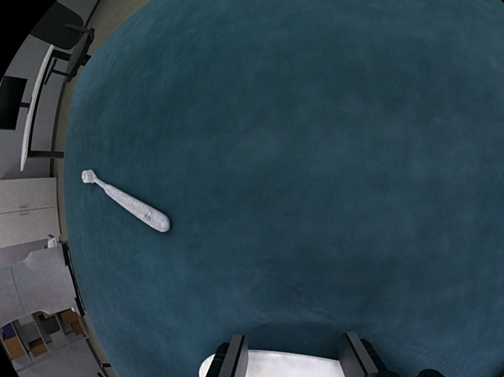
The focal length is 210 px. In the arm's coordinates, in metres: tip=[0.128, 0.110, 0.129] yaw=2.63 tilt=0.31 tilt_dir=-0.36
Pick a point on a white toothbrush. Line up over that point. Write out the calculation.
White toothbrush: pixel (155, 218)
Going straight down, the gripper lands at: (306, 320)
Gap right in the picture ≈ -0.122 m
Gap up in the picture ≈ 0.066 m
Picture right, in the arm's axes = (cos(yaw), sin(yaw)) = (cos(2.63), sin(2.63)) = (-0.872, 0.490)
Picture up, in the arm's axes = (-sin(yaw), cos(yaw)) = (-0.490, -0.872)
Move = gap right * picture right + gap up * picture up = -0.122 * (-0.872, 0.490) + 0.066 * (-0.490, -0.872) = (0.074, -0.117) m
Target = tip + move = (0.128, 0.110) + (0.074, -0.117) = (0.202, -0.007) m
Length of the move = sqrt(0.074^2 + (-0.117)^2) = 0.138 m
Lined up before the move (within 0.02 m)? 0.138 >= 0.02, so no
